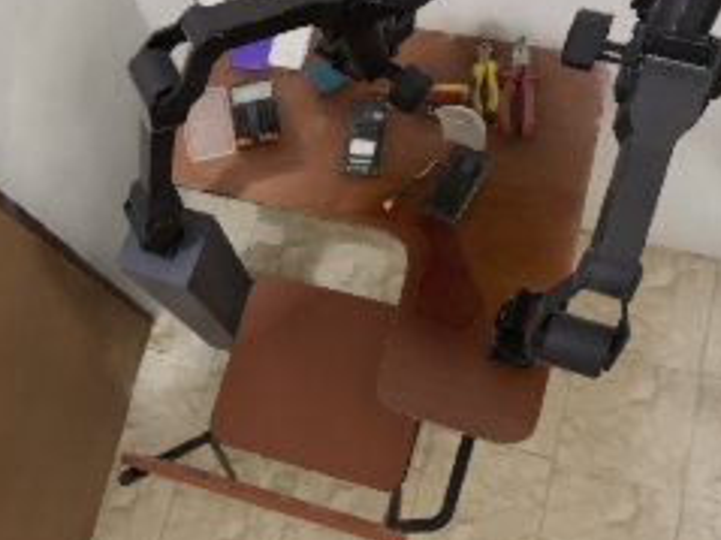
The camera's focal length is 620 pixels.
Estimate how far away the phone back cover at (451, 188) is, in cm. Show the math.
Physical span ≈ 13.8 cm
Edge pixels: (435, 216), (475, 150)
Apparent span = √((475 − 435)² + (216 − 150)²) = 77 px
Depth = focal length × physical span ÷ apparent span = 620 × 13.8 ÷ 77 = 111.1 cm
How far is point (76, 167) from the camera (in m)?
1.230
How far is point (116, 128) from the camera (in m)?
1.349
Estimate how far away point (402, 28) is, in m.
0.867
